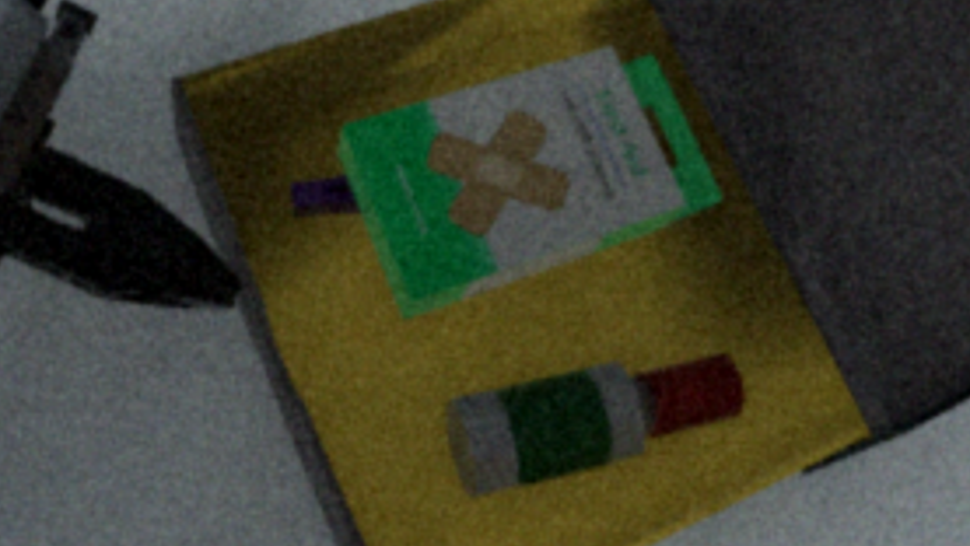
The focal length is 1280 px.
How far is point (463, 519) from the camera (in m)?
0.41
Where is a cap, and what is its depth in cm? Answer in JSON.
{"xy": [695, 386], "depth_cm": 42.1}
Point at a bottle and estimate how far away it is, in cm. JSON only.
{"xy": [590, 400], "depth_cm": 40.4}
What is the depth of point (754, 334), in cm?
46.5
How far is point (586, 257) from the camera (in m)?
0.46
